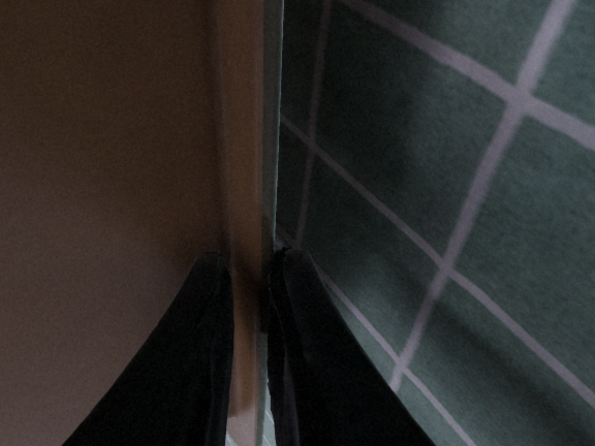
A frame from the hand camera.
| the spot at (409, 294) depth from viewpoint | 11.8 centimeters |
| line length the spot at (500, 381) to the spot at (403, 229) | 3.6 centimeters |
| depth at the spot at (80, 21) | 5.3 centimeters |
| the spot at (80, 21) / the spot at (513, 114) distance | 6.1 centimeters |
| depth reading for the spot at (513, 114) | 7.7 centimeters |
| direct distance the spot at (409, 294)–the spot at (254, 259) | 5.4 centimeters |
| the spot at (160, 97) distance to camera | 6.3 centimeters |
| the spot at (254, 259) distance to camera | 7.7 centimeters |
